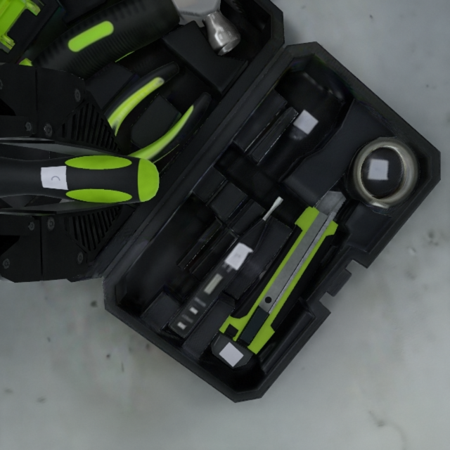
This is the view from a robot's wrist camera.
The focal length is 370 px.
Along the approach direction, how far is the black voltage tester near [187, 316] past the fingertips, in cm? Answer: 6.6 centimeters
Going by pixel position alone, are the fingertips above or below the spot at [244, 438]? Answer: Above
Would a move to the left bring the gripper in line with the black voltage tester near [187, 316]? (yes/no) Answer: No
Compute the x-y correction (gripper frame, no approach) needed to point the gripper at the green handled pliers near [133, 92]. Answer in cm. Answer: Left 0.3 centimeters; up 6.3 centimeters
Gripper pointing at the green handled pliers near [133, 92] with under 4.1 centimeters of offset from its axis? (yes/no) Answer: No
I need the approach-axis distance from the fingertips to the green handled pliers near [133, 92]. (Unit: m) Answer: 0.069 meters
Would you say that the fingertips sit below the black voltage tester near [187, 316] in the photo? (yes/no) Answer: No
